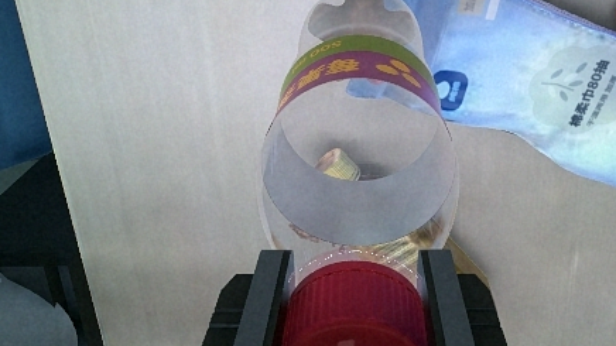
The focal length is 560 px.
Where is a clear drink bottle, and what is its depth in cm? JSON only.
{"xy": [351, 164], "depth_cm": 13.7}
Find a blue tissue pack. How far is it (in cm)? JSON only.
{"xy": [557, 102], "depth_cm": 38.8}
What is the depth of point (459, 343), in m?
0.098
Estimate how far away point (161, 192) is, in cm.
50.8
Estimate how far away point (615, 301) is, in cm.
55.5
